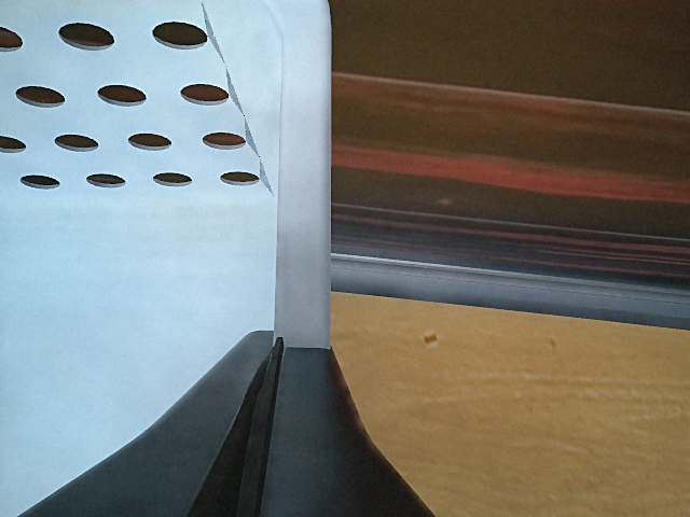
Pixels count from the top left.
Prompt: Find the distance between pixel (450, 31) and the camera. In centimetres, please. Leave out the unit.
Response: 28.3

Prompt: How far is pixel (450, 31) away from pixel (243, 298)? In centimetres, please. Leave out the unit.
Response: 16.7

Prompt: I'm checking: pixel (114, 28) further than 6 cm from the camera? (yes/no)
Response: yes

